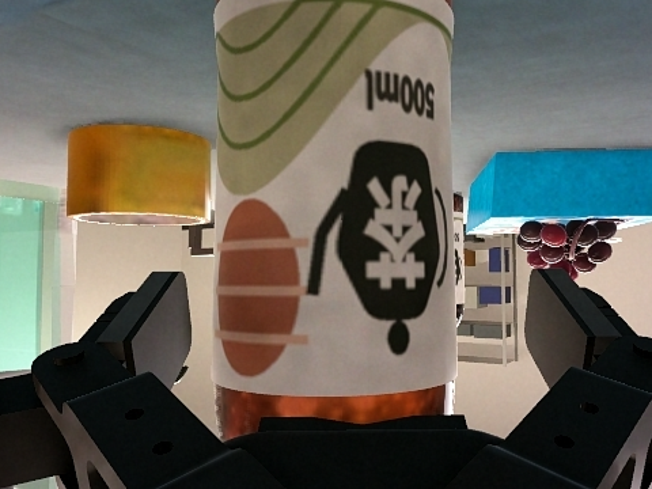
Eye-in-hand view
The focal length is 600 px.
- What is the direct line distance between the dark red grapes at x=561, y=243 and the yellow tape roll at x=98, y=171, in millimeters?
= 320
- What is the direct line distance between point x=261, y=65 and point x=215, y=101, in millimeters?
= 184
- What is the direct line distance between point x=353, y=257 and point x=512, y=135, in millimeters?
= 288
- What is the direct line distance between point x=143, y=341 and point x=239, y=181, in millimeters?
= 47
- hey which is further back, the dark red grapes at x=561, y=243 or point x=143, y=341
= dark red grapes at x=561, y=243
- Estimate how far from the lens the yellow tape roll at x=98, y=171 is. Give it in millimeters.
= 370
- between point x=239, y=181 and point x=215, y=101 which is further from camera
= point x=215, y=101
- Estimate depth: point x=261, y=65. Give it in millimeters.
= 144
